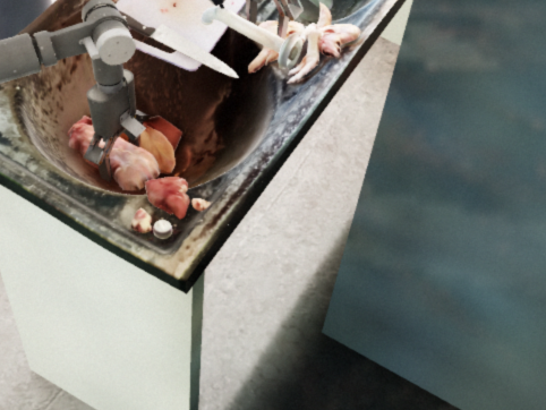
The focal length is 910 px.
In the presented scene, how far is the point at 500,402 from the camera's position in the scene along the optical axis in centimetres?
209.2

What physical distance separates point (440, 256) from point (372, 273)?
21.6 centimetres

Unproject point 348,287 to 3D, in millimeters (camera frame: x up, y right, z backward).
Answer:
(-186, 171, -2074)

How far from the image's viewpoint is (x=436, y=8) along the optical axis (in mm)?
1355

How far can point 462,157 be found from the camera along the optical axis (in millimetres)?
1564

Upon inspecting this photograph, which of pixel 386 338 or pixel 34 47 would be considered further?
pixel 386 338

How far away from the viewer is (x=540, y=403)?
200.4 cm

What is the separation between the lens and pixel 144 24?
1.686m

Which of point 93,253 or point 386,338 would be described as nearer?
point 93,253

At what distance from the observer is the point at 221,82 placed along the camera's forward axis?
1765 millimetres

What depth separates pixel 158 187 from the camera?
146.8 centimetres

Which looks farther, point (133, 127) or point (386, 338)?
point (386, 338)

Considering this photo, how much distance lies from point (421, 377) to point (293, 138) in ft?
2.864

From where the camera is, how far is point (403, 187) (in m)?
1.709

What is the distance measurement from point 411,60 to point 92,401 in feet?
3.722

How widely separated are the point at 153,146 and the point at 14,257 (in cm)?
32.5

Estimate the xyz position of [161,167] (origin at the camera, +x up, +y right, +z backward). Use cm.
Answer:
(7.1, -20.6, -171.0)

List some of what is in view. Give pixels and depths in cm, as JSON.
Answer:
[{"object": "white tap", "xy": [288, 59], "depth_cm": 135.7}, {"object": "knife", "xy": [182, 48], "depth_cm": 165.4}]
